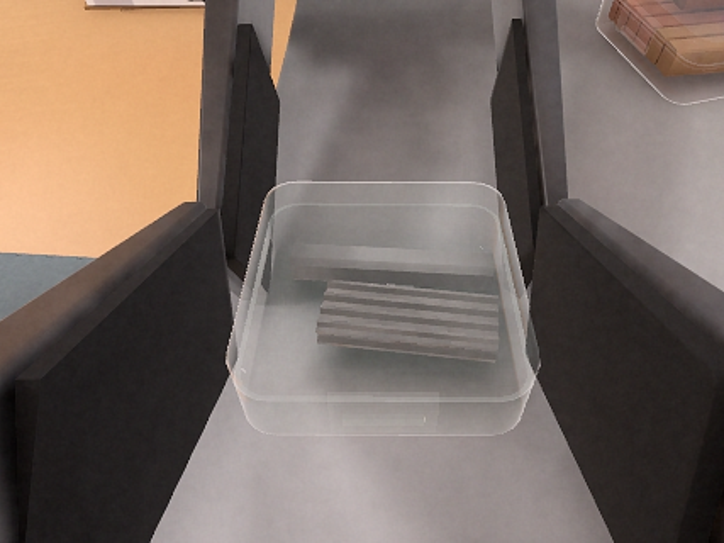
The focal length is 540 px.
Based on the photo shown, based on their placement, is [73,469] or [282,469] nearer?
[73,469]

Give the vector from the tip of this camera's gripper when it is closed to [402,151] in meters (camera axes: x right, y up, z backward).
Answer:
(0.008, 0.037, -0.063)

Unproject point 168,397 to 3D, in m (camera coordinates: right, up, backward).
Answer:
(-0.024, -0.016, -0.069)

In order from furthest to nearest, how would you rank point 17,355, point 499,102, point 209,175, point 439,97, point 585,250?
1. point 439,97
2. point 499,102
3. point 209,175
4. point 585,250
5. point 17,355

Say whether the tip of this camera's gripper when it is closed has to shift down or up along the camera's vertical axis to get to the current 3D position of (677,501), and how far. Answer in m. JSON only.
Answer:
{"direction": "down", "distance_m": 0.018}

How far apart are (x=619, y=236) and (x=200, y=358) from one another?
0.061m

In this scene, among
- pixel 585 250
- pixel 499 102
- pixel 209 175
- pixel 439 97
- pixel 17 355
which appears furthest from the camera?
pixel 439 97

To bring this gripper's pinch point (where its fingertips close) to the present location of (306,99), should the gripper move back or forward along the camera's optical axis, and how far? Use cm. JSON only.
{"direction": "forward", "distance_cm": 7.9}

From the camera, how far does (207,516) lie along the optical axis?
101 mm

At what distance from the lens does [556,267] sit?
0.079 m

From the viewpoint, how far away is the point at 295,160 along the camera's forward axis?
0.514 ft

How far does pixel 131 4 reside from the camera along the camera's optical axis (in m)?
1.598

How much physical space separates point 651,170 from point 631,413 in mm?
118

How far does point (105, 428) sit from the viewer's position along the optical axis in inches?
2.11

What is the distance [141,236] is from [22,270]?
65.0cm

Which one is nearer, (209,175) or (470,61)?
(209,175)

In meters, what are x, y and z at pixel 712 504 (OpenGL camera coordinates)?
(0.030, -0.020, -0.045)

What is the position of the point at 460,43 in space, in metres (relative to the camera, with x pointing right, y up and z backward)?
(0.035, 0.081, -0.191)

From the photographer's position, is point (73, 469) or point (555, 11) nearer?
point (73, 469)

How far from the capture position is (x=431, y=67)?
18.3 cm

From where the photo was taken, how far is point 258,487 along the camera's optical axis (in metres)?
0.103

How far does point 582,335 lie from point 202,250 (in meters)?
0.055

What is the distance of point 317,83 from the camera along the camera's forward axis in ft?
0.585

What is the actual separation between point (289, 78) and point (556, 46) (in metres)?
0.098

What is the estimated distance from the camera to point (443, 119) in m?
0.166

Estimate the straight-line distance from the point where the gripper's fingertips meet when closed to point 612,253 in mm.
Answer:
40

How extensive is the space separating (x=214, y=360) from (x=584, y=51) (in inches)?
6.63
